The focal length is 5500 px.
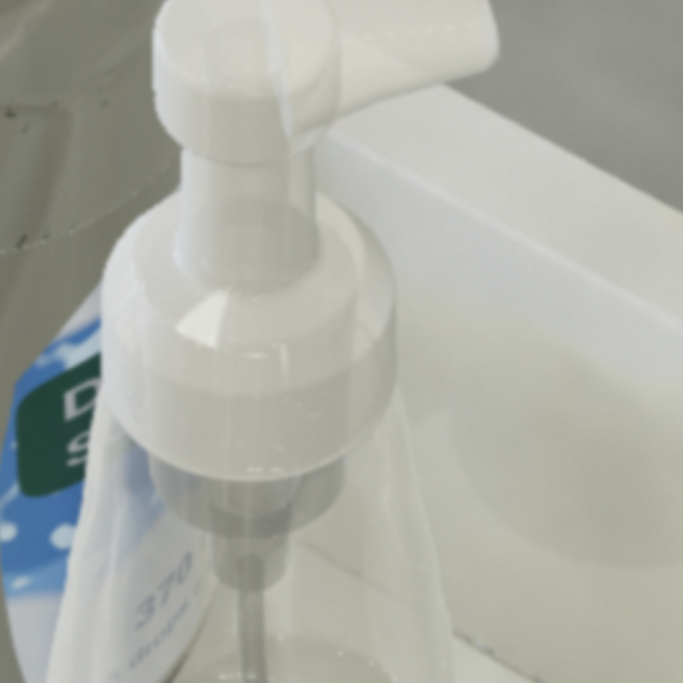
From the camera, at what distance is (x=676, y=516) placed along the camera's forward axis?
86.1 centimetres

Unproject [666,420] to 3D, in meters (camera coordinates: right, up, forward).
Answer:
(0.050, -0.012, 0.847)

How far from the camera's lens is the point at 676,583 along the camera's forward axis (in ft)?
2.86

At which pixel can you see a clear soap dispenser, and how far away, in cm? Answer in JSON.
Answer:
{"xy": [223, 619], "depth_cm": 81.3}

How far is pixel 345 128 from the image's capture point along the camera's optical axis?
2.814ft

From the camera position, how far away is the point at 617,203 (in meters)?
0.85

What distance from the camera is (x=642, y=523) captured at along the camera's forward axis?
0.87 m

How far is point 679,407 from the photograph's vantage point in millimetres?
843

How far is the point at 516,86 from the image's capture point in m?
0.85

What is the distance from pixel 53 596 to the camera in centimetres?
85.4
